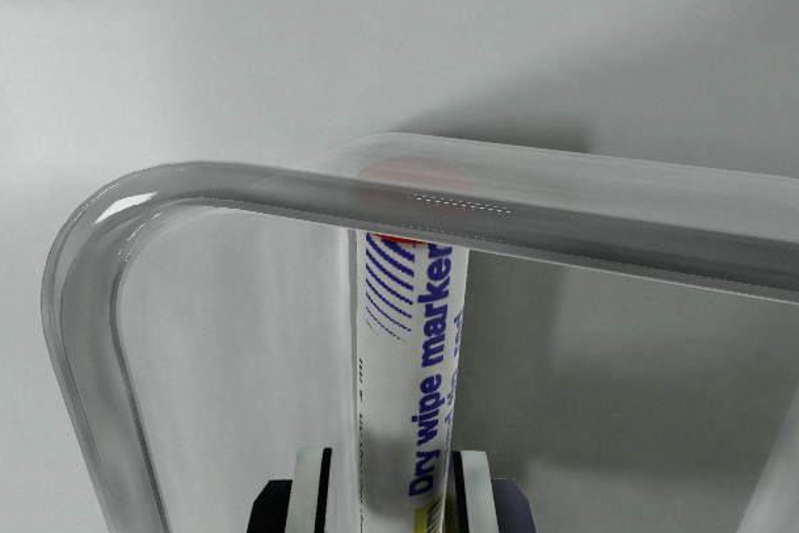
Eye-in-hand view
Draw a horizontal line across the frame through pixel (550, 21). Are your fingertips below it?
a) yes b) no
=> a)
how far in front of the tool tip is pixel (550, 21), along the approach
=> 1.1 cm
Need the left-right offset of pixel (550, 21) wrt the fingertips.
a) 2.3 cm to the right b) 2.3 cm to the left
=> a)
